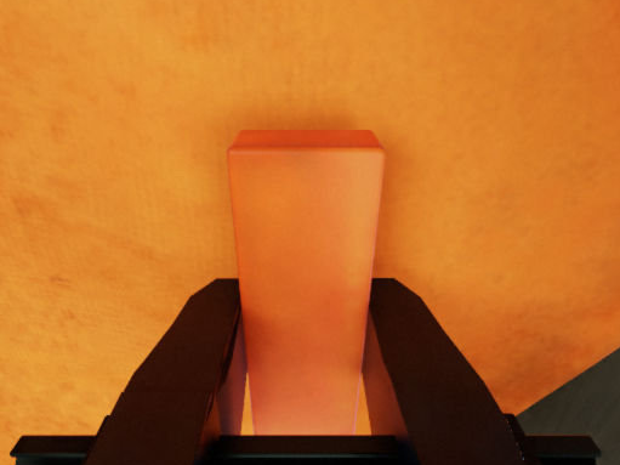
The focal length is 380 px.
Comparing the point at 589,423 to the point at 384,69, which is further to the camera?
the point at 589,423

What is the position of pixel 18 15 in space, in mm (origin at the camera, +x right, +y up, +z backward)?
(-61, 45, -78)

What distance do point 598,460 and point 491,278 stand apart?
0.371ft

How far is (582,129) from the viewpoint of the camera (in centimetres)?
9.0

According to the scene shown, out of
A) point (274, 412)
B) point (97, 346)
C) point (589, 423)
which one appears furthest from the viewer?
point (589, 423)

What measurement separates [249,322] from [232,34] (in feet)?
0.207

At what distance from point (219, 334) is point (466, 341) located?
3.29 inches

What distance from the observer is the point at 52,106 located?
0.286 ft

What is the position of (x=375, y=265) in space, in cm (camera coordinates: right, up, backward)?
(1.8, -0.9, -10.8)

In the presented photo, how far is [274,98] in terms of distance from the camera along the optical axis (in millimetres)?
86

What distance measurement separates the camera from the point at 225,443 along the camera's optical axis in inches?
2.53

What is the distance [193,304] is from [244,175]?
3.4cm

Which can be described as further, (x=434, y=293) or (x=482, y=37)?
(x=434, y=293)

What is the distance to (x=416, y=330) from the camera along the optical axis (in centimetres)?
8.0

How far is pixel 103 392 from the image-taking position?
0.444ft

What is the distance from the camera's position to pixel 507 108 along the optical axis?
88 mm

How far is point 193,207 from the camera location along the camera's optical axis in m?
0.099
